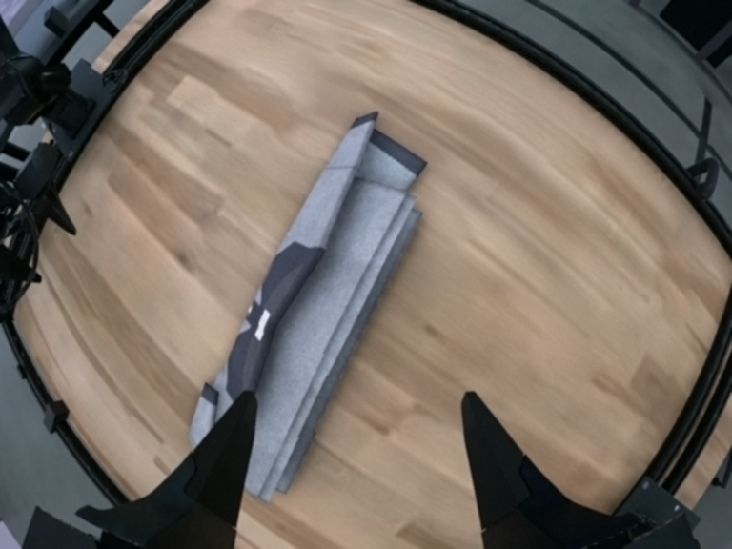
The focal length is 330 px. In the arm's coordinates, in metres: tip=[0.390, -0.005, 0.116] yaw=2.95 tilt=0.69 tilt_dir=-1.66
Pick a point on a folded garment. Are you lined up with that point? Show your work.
Folded garment: at (285, 319)
Spot straight below the gripper: (378, 347)
Offset right in the picture ~ -0.074 m
Offset up in the picture ~ 0.024 m
Picture right, in the arm's axes = (cos(yaw), sin(yaw)) = (cos(2.95), sin(2.95)) = (-0.982, 0.190)
Picture up, in the arm's axes = (-sin(yaw), cos(yaw)) = (-0.190, -0.982)
Move = offset right * picture right + offset up * picture up = -0.074 * (-0.982, 0.190) + 0.024 * (-0.190, -0.982) = (0.068, -0.038) m
New position = tip + move = (0.390, -0.005) + (0.068, -0.038) = (0.458, -0.043) m
Distance to move = sqrt(0.068**2 + (-0.038)**2) = 0.078 m
Lined up (within 0.02 m)? 0.078 >= 0.02, so no
